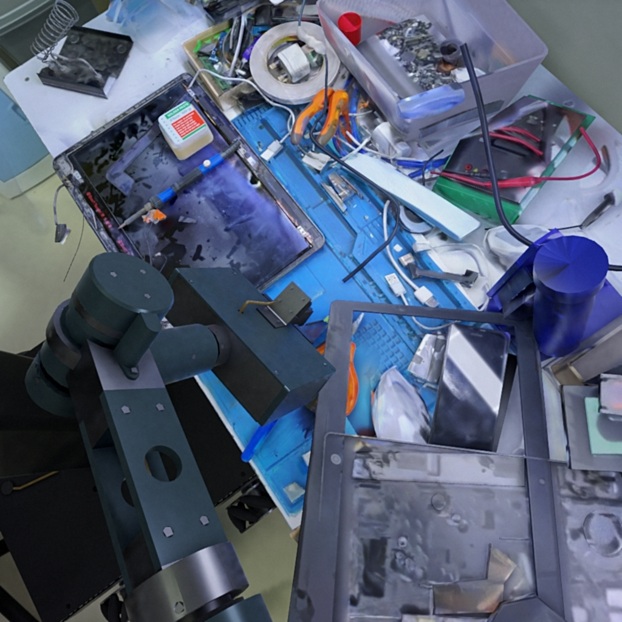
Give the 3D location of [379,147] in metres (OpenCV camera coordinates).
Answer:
(0.088, -0.209, 0.596)

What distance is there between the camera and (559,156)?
561 millimetres

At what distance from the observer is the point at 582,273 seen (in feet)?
1.210

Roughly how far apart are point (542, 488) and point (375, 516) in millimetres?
165

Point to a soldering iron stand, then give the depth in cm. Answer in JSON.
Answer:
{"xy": [86, 53], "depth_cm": 71.0}

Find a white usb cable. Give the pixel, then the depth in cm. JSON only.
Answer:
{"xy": [423, 294], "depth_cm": 55.6}

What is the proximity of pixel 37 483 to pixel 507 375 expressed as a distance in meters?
1.006

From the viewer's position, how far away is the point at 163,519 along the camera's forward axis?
195mm

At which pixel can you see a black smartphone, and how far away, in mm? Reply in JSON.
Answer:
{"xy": [464, 426], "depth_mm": 494}

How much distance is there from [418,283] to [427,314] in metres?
0.067

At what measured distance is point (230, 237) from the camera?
0.598 m

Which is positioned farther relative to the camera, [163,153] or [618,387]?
[163,153]

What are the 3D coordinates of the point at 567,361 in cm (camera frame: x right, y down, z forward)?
(25.4, 5.0, 46.0)

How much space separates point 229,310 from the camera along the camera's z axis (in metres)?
0.403

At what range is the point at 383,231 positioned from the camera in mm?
590

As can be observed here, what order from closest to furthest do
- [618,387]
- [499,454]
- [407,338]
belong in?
[618,387], [499,454], [407,338]

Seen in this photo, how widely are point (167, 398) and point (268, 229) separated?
0.385 metres

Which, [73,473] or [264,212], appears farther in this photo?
[73,473]

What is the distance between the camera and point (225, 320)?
386mm

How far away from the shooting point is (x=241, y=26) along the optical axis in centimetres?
65.4

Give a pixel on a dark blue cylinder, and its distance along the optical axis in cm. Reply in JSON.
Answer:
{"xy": [568, 269], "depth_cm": 37.4}
